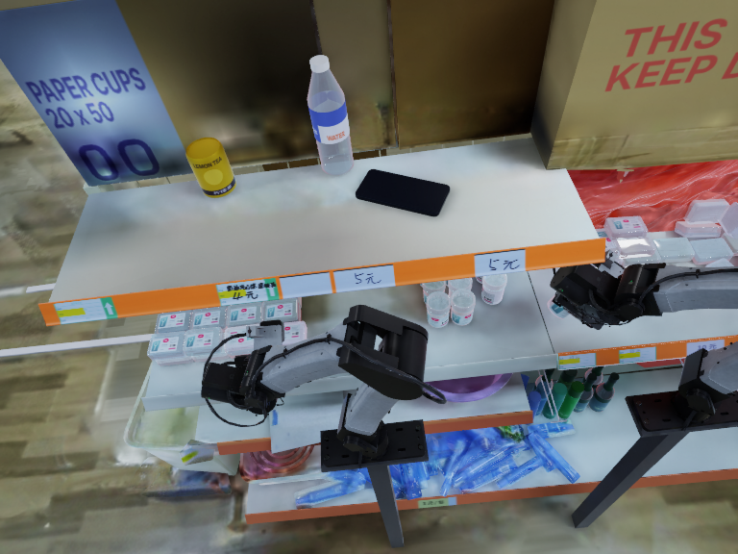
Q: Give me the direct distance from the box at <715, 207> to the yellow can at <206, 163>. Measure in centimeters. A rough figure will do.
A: 114 centimeters
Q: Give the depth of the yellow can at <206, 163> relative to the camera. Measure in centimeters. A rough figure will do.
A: 89 centimeters
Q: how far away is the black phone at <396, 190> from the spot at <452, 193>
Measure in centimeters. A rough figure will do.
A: 10 centimeters
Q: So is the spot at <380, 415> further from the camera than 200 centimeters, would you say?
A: No
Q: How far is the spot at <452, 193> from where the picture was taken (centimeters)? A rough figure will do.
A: 90 centimeters
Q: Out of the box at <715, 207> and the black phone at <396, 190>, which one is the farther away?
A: The box
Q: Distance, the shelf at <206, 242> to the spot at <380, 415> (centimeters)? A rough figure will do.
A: 42 centimeters
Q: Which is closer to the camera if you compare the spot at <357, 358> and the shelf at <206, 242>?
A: The spot at <357, 358>
